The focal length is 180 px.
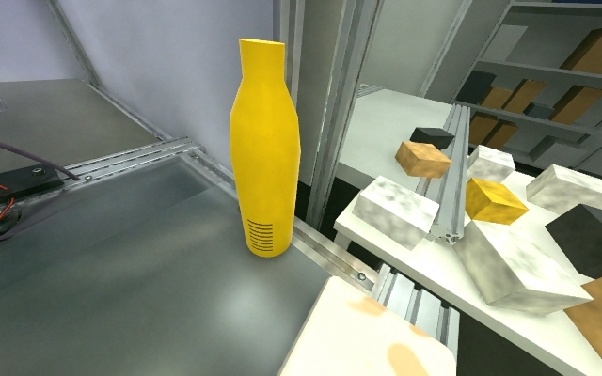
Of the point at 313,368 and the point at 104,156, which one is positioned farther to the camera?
the point at 104,156

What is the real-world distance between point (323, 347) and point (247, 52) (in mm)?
192

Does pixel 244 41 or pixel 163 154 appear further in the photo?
pixel 163 154

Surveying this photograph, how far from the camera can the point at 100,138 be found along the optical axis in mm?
403

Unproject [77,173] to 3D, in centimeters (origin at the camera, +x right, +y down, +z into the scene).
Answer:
(-38.7, -2.5, 31.2)

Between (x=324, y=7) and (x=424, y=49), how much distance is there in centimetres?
123.7

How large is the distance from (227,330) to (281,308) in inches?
2.12

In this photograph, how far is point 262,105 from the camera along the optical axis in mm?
119

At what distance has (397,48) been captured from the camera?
3.832 feet

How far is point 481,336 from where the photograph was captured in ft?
2.778

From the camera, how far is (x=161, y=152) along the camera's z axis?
38.5cm

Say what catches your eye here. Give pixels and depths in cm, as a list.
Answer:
- white marbled block (510, 253): 25.6 cm
- yellow bottle (261, 187): 15.0 cm

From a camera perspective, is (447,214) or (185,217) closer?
(185,217)

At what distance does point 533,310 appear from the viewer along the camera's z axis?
251 millimetres

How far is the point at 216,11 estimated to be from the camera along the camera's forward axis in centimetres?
21.8

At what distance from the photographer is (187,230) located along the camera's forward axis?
24.9 centimetres

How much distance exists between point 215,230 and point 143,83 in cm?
50.1

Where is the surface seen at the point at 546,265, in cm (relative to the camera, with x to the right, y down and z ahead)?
(33.5, 10.6, 24.7)
